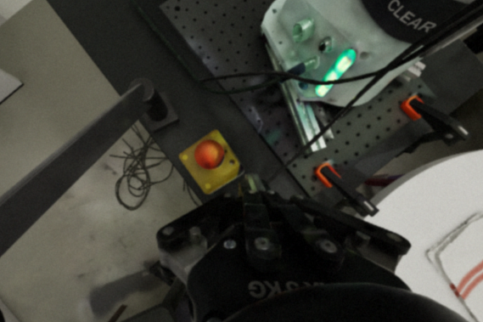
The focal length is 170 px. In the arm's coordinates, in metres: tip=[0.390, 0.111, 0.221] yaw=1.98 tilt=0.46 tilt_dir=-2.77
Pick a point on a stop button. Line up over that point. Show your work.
Stop button: at (201, 162)
Spot straight below the gripper: (234, 184)
Error right in the image: about -0.054 m
Error up in the image: about 0.027 m
Image right, in the arm's axes = (cos(yaw), sin(yaw)) = (cos(1.98), sin(1.98)) = (-0.398, 0.917)
Image up, in the arm's axes = (-sin(yaw), cos(yaw)) = (-0.917, -0.398)
Move = error right * image right + error up * image up = -0.054 * (-0.398, 0.917) + 0.027 * (-0.917, -0.398) = (-0.003, -0.060) m
Goal = tip + move = (0.390, 0.111) + (-0.003, -0.060) = (0.387, 0.051) m
Distance to move = sqrt((-0.003)^2 + (-0.060)^2) = 0.060 m
Already lined up (within 0.02 m)? 0.060 >= 0.02, so no
